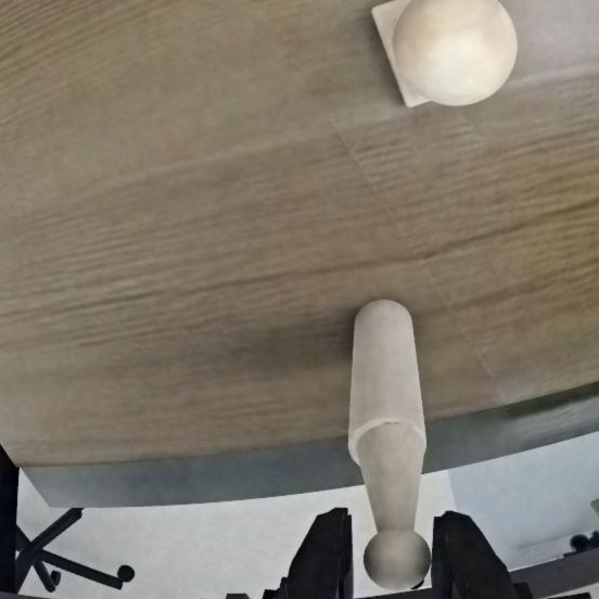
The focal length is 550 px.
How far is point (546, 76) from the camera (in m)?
0.230
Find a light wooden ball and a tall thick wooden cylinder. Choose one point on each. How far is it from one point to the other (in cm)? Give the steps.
Light wooden ball: at (431, 54), depth ≈ 15.7 cm
Tall thick wooden cylinder: at (395, 384), depth ≈ 20.4 cm
Offset across the image ≈ 11.2 cm
Depth offset = 20.4 - 15.7 = 4.7 cm
Total distance = √(offset across the image² + depth offset²) = √(11.2² + 4.7²) = 12.1 cm
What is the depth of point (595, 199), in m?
0.251
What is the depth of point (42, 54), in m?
0.221
